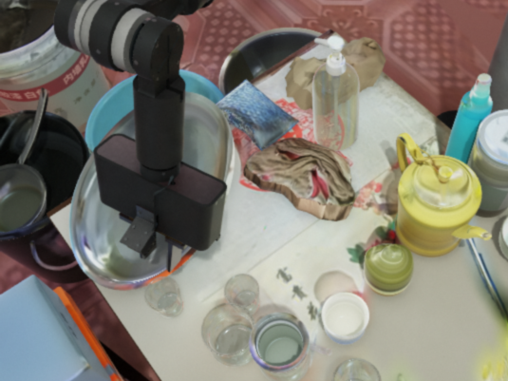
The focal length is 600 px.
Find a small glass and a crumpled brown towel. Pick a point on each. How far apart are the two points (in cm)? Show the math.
Small glass: at (168, 303), depth ~ 85.5 cm
Crumpled brown towel: at (313, 193), depth ~ 90.2 cm
Offset in the image plane ~ 26.3 cm
Depth offset = 90.2 - 85.5 = 4.7 cm
Straight-line distance = sqrt(offset in the image plane**2 + depth offset**2) = sqrt(26.3**2 + 4.7**2) = 26.7 cm
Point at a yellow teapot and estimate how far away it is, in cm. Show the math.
Location: (447, 231)
Opposite edges: (398, 195), (481, 195)
Size in the image = 481 - 398 = 83 px
Real size ~ 10.9 cm
Distance from the camera = focal length * real size / size in the image = 600 * 10.9 / 83 = 78.8 cm
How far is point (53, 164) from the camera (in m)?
1.338
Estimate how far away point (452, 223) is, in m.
0.777
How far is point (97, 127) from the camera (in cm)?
154.9
